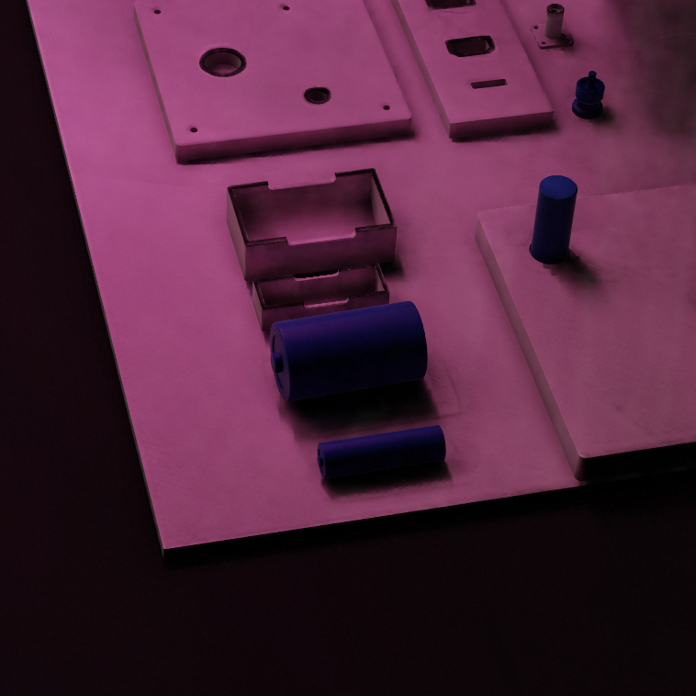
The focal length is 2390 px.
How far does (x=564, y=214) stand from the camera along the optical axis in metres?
1.003

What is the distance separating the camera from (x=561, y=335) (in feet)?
3.248

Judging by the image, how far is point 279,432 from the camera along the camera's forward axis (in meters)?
0.961

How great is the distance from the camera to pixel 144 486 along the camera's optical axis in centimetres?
94.6

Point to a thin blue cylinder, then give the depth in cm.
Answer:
(363, 450), 93.8 cm

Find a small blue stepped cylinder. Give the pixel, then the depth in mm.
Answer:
(589, 87), 1108 mm

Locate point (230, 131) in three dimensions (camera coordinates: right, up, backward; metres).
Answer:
(-0.053, 0.098, -1.081)

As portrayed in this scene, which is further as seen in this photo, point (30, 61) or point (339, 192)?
point (30, 61)

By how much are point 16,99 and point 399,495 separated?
0.302 metres

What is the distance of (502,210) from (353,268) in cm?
7.6

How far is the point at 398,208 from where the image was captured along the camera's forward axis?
1.062 m

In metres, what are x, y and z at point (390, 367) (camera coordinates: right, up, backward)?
(0.017, -0.008, -0.964)

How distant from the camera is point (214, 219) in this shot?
1051mm

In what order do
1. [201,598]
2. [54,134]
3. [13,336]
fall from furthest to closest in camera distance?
[54,134] → [13,336] → [201,598]

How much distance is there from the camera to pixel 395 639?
897 mm

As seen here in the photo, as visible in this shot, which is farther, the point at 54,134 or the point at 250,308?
the point at 54,134

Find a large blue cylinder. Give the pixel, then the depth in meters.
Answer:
(400,338), 0.962 meters

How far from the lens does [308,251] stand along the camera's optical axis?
3.348 ft

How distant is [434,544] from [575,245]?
16.9 centimetres

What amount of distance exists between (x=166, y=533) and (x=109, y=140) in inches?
9.32
